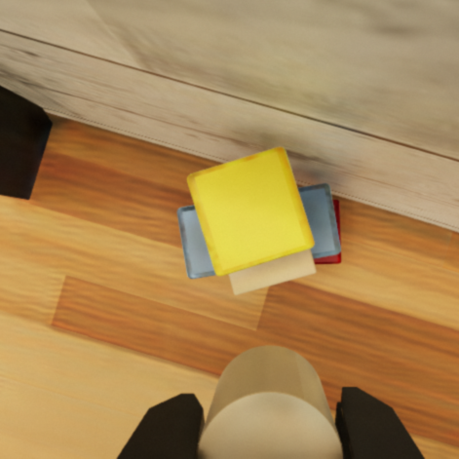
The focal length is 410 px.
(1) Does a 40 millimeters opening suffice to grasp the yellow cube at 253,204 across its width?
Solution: yes
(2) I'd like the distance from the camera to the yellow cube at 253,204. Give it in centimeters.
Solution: about 11.1 centimeters
